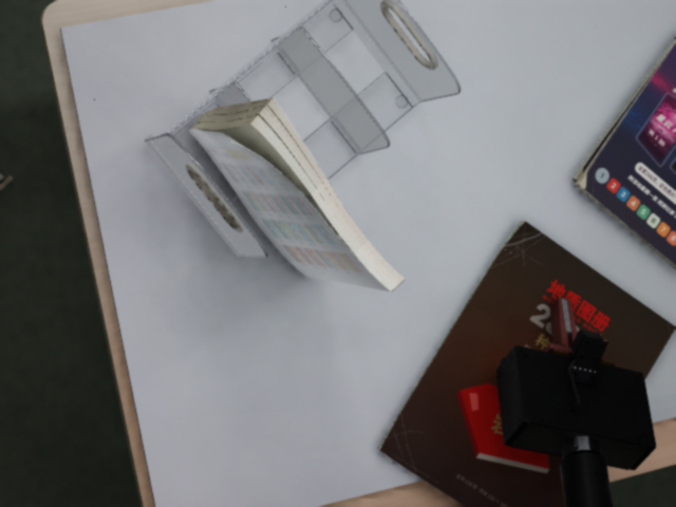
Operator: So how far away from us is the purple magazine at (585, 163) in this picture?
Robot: Around 1.78 m.
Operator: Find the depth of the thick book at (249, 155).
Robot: Around 1.47 m.
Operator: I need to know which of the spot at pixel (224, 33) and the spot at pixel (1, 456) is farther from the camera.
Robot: The spot at pixel (1, 456).
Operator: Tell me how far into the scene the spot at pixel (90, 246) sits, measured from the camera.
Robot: Around 1.67 m.
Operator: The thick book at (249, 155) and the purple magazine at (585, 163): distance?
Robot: Around 0.44 m.
